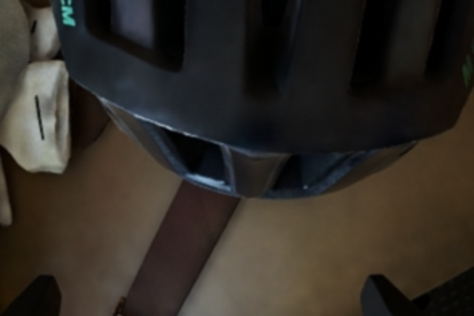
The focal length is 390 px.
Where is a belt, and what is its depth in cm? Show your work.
Location: (173, 241)
Opposite edges: (144, 257), (195, 283)
Span in the image = √((195 - 144)² + (283 - 257)²) = 57 px
Physical span ≈ 4.1 cm
Depth = focal length × physical span / span in the image = 390 × 4.1 / 57 = 28.1 cm
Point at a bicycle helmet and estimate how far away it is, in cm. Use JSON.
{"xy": [388, 81], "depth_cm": 11.3}
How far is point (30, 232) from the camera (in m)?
0.311
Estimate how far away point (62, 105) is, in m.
0.273
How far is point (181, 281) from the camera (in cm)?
27.5
